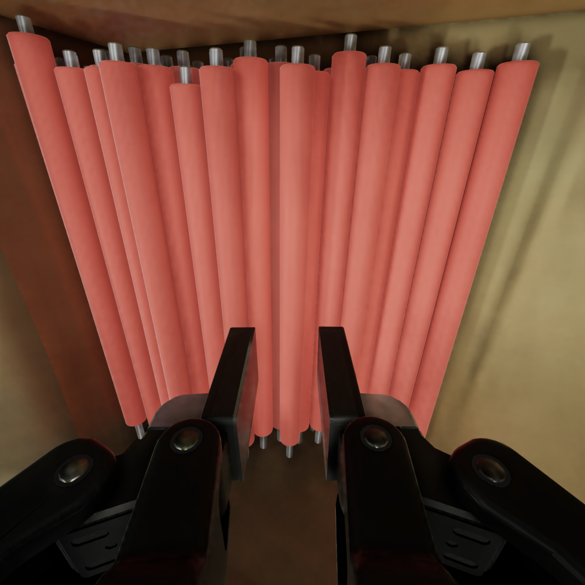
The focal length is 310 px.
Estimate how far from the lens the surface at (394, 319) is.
18.4 centimeters

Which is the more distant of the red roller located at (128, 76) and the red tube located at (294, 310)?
the red tube

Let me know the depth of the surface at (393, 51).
14.4 centimeters

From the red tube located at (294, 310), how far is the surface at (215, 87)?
10.7 centimeters

